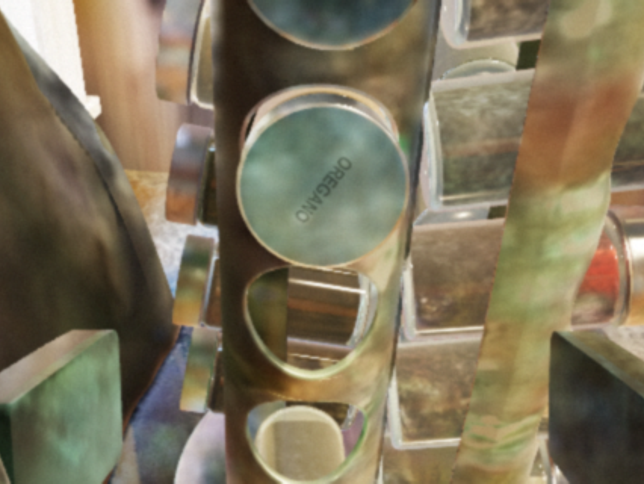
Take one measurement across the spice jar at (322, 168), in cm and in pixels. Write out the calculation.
True size ≈ 4.7 cm
Opposite edges: (322, 87), (322, 268)
Size in pixels = 268 − 87 = 181 px
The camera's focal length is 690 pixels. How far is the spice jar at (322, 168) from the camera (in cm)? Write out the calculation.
Distance from the camera = focal length × true size ÷ size in pixels = 690 × 4.7 ÷ 181 = 17.9 cm
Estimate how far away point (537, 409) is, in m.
0.259
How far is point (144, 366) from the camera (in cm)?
45.3
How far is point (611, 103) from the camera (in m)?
0.196
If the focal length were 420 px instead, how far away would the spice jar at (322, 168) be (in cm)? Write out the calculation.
Distance from the camera = focal length × true size ÷ size in pixels = 420 × 4.7 ÷ 181 = 10.9 cm
